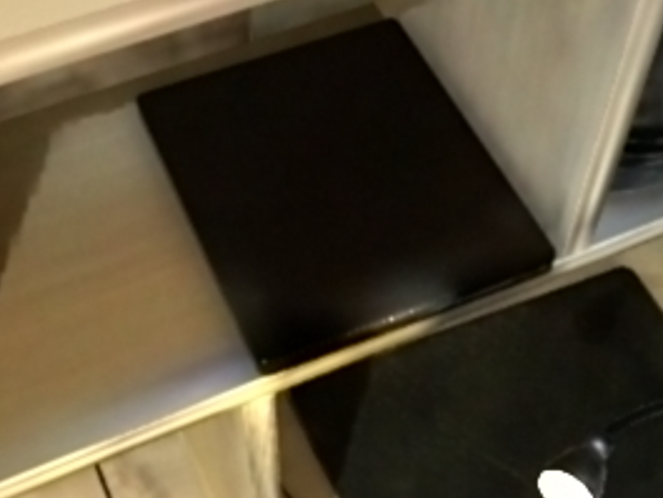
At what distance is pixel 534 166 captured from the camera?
62.4 cm

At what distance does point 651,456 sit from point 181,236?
0.62 meters

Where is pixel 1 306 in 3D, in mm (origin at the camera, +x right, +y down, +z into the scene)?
(-184, 32, 611)

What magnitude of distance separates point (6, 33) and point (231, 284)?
27.4cm

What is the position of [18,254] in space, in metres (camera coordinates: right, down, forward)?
(-0.180, 0.003, 0.633)

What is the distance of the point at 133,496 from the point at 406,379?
295 millimetres

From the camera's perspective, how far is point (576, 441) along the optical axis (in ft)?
3.52

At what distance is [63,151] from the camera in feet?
2.23

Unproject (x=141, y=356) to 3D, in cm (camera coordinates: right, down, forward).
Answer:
(-10.3, 5.8, 59.3)

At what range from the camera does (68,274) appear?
0.62 metres

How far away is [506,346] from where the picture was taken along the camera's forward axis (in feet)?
3.75

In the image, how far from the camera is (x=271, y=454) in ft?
2.16

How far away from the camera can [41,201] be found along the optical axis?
656mm

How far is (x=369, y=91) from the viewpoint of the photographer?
2.256 ft

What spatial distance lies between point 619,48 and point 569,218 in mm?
125

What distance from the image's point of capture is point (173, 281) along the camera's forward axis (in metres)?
0.62

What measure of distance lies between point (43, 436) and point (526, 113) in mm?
311

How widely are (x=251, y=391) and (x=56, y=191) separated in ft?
0.59
